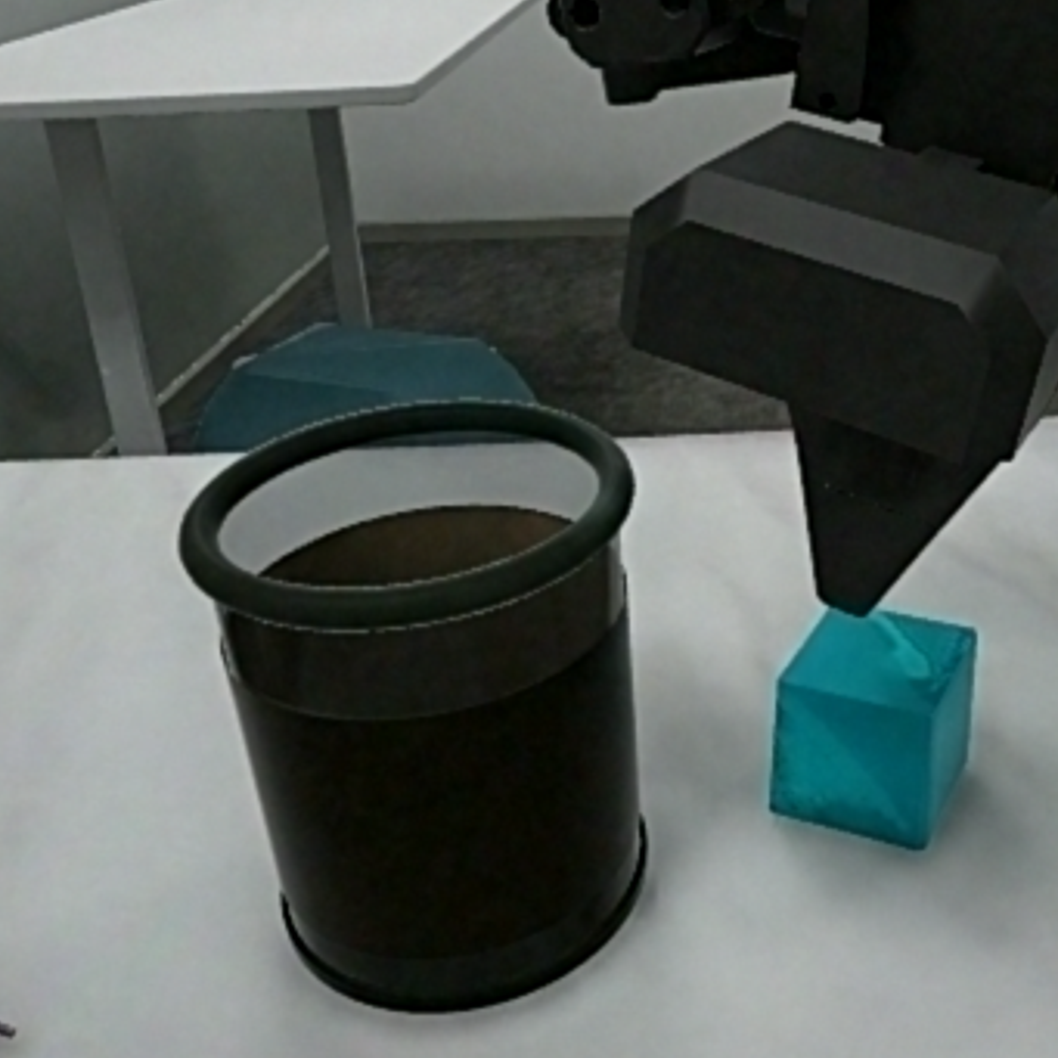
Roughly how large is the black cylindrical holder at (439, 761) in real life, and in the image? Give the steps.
Actual size ≈ 12.9 cm
Edge pixels: (376, 409), (542, 988)
Apparent size = sqrt((542 - 376)^2 + (988 - 409)^2) = 602 px
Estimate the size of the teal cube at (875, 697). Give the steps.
Actual size ≈ 5.3 cm
Edge pixels: (849, 831), (893, 611)
Apparent size = sqrt((893 - 849)^2 + (831 - 611)^2) = 224 px
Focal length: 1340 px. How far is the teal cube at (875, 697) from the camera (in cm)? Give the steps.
Distance from the camera = focal length * actual size / apparent size = 1340 * 5.3 / 224 = 31.7 cm
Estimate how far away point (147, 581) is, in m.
0.445
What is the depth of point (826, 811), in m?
0.315
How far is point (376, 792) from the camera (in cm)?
25.1
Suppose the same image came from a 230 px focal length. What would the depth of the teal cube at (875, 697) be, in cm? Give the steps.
Distance from the camera = focal length * actual size / apparent size = 230 * 5.3 / 224 = 5.4 cm
